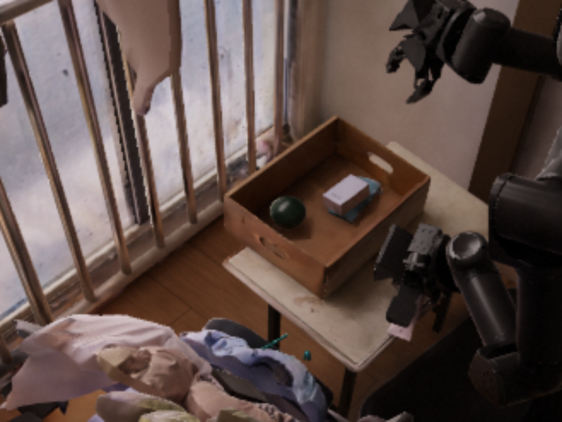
The brown cardboard box at (308, 258) and the beige puffy jacket at (168, 364) are 49 cm apart.
Out of the surface at (520, 383) and the brown cardboard box at (308, 258), the one further from the camera is the brown cardboard box at (308, 258).
Of the surface at (376, 272) and the beige puffy jacket at (168, 364), the camera is farther from the surface at (376, 272).
When the surface at (323, 164) and the surface at (559, 303) are compared by camera distance, the farther is the surface at (323, 164).
